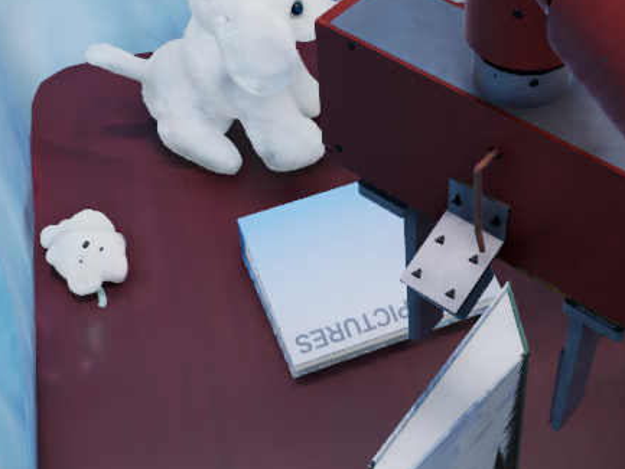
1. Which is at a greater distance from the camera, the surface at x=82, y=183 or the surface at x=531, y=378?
the surface at x=82, y=183
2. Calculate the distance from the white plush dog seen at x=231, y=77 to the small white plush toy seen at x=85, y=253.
16.6 cm
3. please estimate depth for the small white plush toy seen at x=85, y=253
85.7 cm
